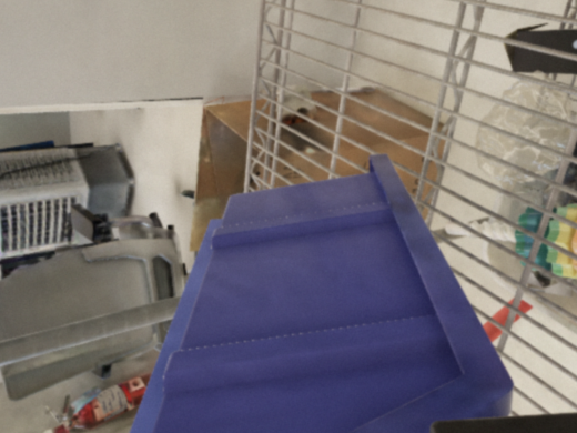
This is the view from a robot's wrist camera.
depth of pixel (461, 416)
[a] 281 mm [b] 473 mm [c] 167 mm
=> [c]
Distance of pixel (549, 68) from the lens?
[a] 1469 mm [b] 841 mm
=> [b]
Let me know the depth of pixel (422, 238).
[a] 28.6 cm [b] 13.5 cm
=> [a]
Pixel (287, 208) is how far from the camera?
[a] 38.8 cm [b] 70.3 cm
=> [a]
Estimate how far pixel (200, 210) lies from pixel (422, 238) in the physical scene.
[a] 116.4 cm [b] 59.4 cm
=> [a]
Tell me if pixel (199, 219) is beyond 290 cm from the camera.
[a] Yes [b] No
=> [b]
